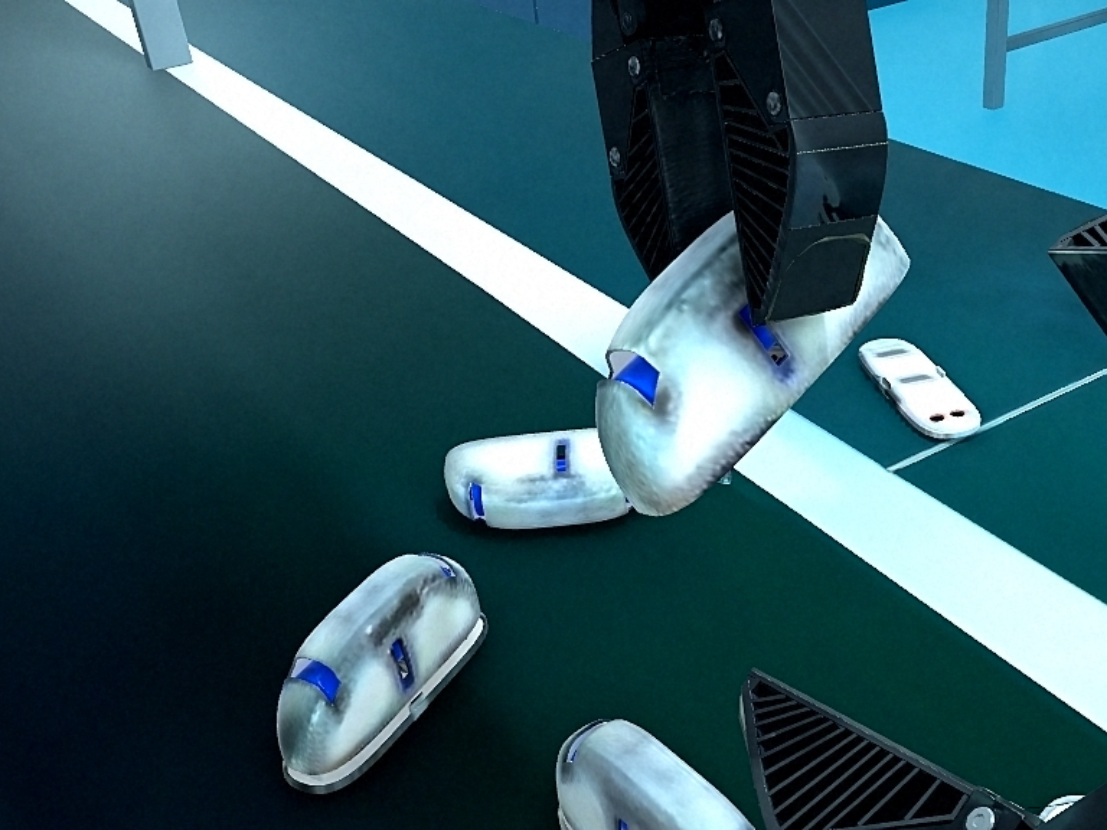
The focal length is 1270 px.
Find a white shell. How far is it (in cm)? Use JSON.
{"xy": [444, 608], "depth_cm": 46.2}
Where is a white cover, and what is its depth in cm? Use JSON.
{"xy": [917, 384], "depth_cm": 62.2}
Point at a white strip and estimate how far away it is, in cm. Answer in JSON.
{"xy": [1009, 607], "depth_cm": 48.1}
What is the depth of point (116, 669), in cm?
48.8
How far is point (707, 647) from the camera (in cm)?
47.2
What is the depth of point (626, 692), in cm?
45.5
